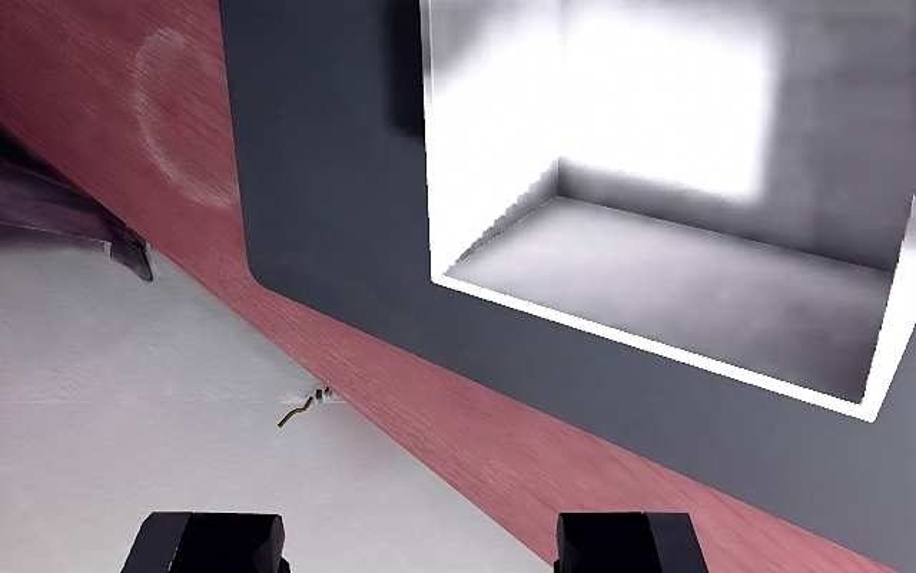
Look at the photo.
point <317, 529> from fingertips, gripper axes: 2.1 inches to the left; 7.4 inches down; 7.1 inches forward.
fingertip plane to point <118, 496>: 7.0 inches.
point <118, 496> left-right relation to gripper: Left.
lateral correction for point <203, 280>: Left.
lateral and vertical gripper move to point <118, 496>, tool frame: 5.2 inches to the left; 6.5 inches down.
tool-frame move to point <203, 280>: 4.6 inches to the left; 4.8 inches down; 10.8 inches forward.
